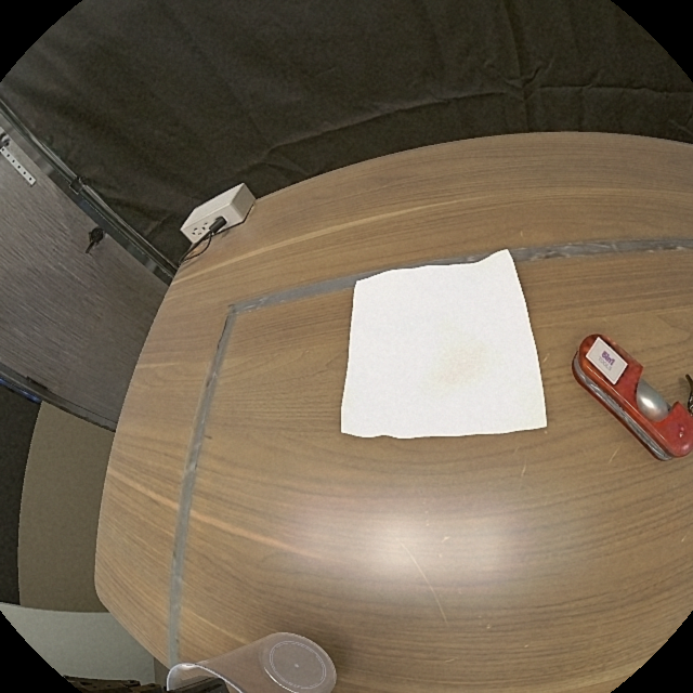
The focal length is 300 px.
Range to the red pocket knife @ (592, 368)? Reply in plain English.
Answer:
145 mm or so.
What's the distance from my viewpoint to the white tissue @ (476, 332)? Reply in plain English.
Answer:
The camera is 217 mm from the white tissue @ (476, 332).
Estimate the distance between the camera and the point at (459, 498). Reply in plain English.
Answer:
Looks like 169 mm.
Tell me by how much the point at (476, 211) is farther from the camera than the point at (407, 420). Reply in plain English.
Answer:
By about 73 mm.
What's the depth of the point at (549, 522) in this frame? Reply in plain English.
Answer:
About 136 mm from the camera.
